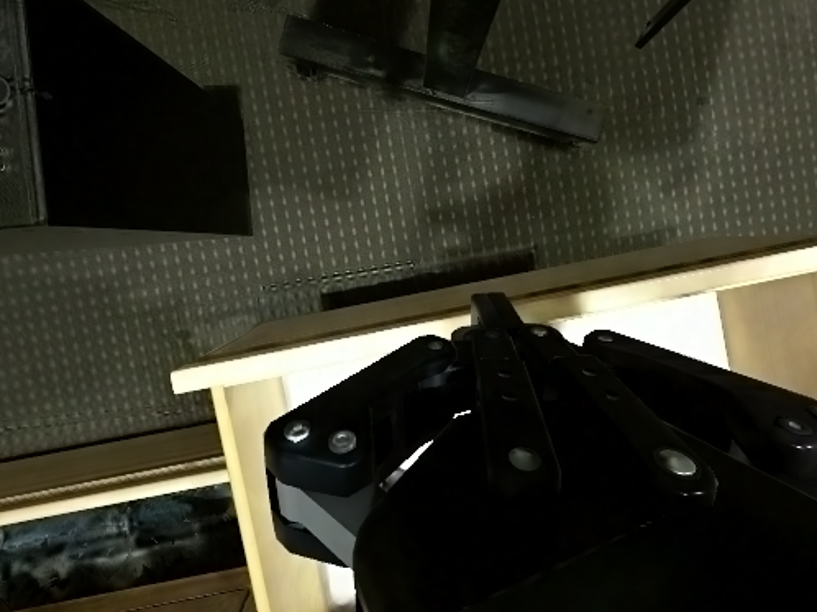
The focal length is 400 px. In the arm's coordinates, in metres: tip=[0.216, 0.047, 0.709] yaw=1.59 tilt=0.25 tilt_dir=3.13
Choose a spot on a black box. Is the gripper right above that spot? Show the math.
Black box: at (30, 159)
Going straight down, the gripper lands at: (424, 257)
Offset right in the image ≈ -0.358 m
Offset up in the image ≈ 0.104 m
Image right, in the arm's axes = (cos(yaw), sin(yaw)) = (cos(1.59), sin(1.59)) = (-0.019, 1.000)
Image up, in the arm's axes = (-sin(yaw), cos(yaw)) = (-1.000, -0.019)
Move = offset right · image right + offset up · image up = -0.358 · (-0.019, 1.000) + 0.104 · (-1.000, -0.019) = (-0.097, -0.360) m
Goal = tip + move = (0.216, 0.047) + (-0.097, -0.360) = (0.119, -0.313) m
Length of the move = √((-0.097)² + (-0.360)²) = 0.373 m
Lined up (within 0.02 m)? 0.373 ≥ 0.02, so no
